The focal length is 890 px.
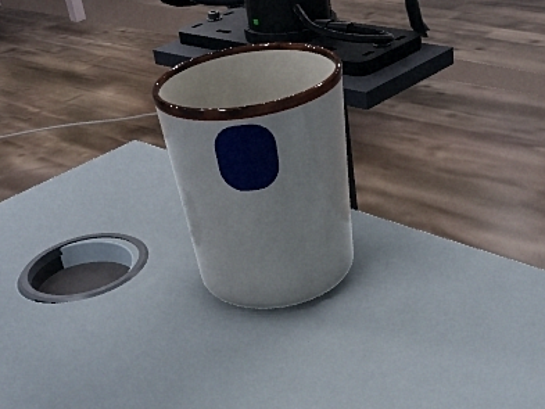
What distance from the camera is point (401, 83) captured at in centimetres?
59.1

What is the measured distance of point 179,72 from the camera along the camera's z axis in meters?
0.386

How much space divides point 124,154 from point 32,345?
0.199 meters

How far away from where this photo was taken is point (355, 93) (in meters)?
0.575

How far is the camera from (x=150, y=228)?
1.518 feet

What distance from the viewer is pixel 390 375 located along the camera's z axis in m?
0.328

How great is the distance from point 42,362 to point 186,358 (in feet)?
0.204

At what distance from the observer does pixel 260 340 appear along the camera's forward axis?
1.180 feet

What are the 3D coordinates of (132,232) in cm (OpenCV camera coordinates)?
(-7.3, 1.5, 46.1)

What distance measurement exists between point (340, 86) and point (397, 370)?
114 mm

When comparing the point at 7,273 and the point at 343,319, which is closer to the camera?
the point at 343,319

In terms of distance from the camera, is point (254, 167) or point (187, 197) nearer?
point (254, 167)

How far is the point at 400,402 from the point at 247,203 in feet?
0.320

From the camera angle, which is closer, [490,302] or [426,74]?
[490,302]

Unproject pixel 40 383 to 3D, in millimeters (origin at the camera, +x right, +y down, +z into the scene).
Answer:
(-93, 72, 355)

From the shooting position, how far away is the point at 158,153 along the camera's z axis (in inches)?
21.67

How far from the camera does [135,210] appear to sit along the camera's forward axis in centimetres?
48.4

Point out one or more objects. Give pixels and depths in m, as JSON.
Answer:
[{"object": "white mug", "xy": [232, 117], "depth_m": 0.331}]
